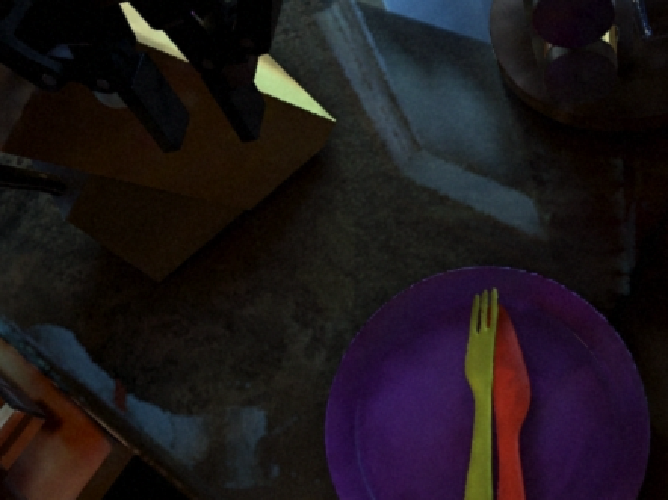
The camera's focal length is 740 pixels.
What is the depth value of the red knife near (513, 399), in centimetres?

Approximately 42.6 centimeters

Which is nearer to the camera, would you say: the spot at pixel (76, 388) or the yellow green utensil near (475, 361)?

The yellow green utensil near (475, 361)

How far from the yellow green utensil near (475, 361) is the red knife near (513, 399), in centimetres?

Approximately 3.4 centimeters

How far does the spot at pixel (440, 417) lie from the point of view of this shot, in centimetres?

Approximately 45.0 centimeters

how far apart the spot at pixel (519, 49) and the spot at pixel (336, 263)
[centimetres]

Approximately 20.1 centimeters

